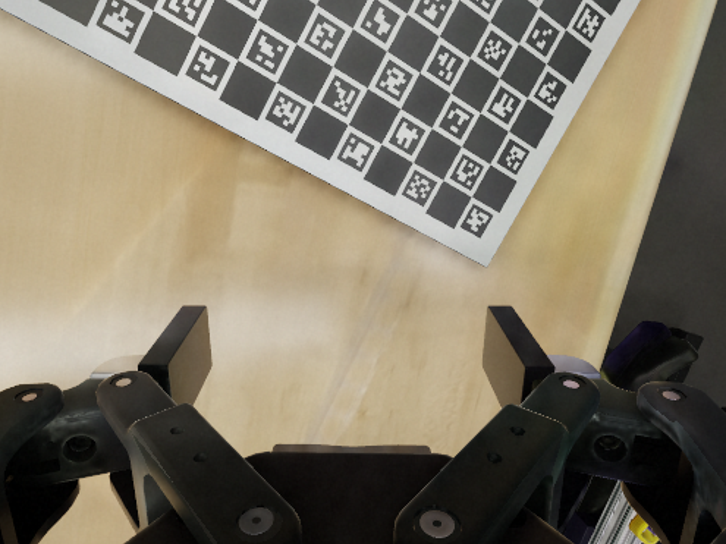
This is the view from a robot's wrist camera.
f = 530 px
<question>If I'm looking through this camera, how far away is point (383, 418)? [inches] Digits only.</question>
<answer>12.8</answer>
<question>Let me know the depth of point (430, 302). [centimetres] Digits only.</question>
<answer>31.2</answer>
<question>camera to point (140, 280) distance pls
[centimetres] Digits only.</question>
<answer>26.2</answer>
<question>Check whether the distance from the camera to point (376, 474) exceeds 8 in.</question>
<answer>Nope.</answer>
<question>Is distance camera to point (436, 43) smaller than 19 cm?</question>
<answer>Nope.</answer>
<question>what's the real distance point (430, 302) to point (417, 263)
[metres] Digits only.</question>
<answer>0.026</answer>
